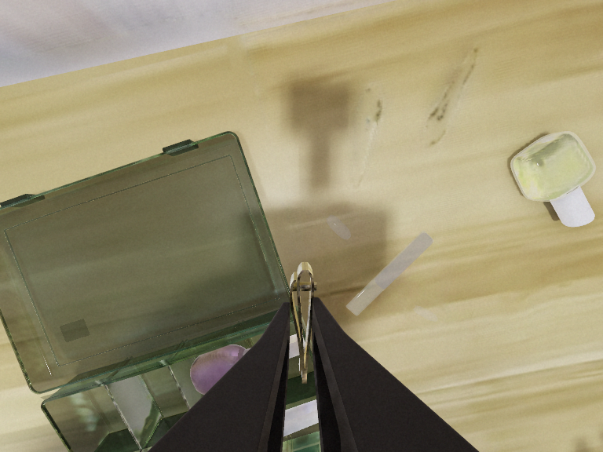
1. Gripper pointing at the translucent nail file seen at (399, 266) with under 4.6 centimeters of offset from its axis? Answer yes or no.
No
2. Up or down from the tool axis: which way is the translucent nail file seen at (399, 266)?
Down
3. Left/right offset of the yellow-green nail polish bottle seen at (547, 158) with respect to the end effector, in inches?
Right: 6.2 inches
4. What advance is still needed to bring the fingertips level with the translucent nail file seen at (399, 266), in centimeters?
6.7 centimeters
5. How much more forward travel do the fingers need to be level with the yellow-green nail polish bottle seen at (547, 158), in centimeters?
6.6 centimeters
